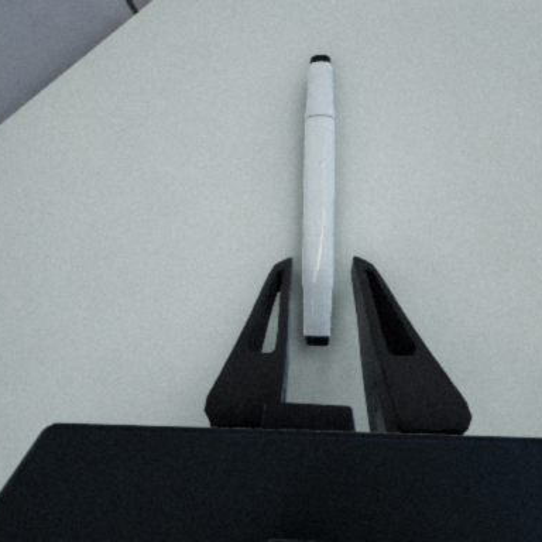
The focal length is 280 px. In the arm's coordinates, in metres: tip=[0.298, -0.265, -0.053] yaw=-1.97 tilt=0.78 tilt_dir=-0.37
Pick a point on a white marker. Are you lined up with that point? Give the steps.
White marker: pixel (323, 192)
Going straight down, the gripper lands at: (321, 271)
Error right in the picture ≈ 0.001 m
Error up in the picture ≈ 0.039 m
Picture right, in the arm's axes = (cos(yaw), sin(yaw)) = (cos(-1.97), sin(-1.97)) = (-0.389, -0.921)
Picture up, in the arm's axes = (-sin(yaw), cos(yaw)) = (0.921, -0.389)
Move = error right * picture right + error up * picture up = 0.001 * (-0.389, -0.921) + 0.039 * (0.921, -0.389) = (0.036, -0.016) m
Target = tip + move = (0.298, -0.265) + (0.036, -0.016) = (0.334, -0.281) m
Distance to move = sqrt(0.036^2 + (-0.016)^2) = 0.039 m
Lined up (within 0.02 m)? 0.039 >= 0.02, so no
